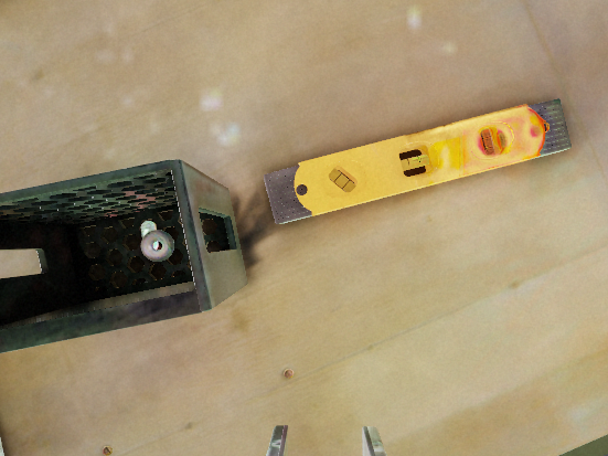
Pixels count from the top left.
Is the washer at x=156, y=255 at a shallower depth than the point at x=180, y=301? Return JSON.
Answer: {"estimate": false}
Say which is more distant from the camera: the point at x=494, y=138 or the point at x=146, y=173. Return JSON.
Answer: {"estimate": "point at x=494, y=138"}
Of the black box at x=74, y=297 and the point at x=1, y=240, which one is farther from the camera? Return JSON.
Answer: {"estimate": "black box at x=74, y=297"}
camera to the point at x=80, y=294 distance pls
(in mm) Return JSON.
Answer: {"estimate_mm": 351}
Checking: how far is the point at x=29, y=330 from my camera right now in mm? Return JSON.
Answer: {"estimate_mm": 223}
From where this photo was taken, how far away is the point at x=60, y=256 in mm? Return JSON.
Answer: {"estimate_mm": 336}
